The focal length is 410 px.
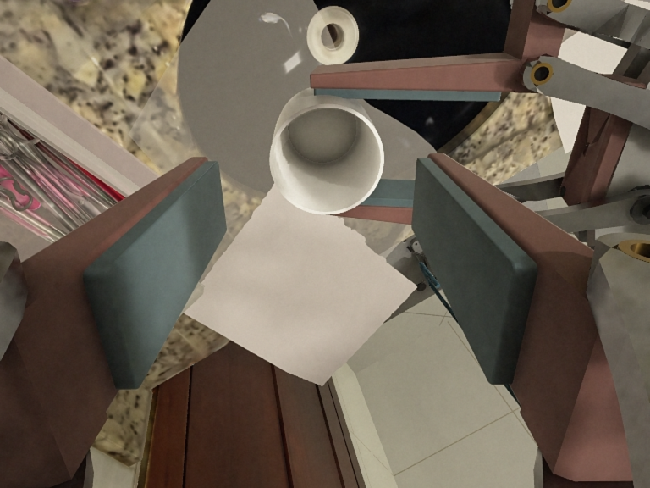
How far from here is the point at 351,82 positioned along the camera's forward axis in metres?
0.130

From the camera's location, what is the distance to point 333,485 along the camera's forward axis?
87.8cm

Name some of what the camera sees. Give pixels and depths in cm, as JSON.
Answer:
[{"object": "silver scissors", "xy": [89, 207], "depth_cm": 34.8}, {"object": "small cup", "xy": [346, 161], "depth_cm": 17.1}, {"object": "metallic instrument", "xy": [26, 170], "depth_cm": 32.5}, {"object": "white paper sheet", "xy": [267, 278], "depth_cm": 43.8}, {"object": "clear plastic box", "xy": [132, 177], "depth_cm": 30.8}, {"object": "thin dental instrument", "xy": [56, 158], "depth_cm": 32.9}]

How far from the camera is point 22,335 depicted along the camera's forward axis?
4.1 centimetres

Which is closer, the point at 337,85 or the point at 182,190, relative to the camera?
the point at 182,190

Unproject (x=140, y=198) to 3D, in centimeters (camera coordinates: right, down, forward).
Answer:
(-3.3, -0.8, 7.4)

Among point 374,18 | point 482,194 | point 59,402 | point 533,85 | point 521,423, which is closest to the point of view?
point 59,402

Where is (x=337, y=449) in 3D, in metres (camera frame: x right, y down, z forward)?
(0.030, 0.504, 1.006)

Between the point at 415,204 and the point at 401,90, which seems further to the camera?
the point at 401,90

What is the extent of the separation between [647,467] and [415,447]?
1653mm

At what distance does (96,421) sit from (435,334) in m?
1.840

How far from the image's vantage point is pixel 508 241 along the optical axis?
5.7 cm

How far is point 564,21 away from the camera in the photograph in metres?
0.111

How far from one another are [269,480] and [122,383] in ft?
2.261

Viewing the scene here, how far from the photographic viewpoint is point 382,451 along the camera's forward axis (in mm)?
1496

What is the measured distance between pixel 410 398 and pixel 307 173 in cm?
162.6

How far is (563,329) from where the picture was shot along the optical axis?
0.045m

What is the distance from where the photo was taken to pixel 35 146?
321mm
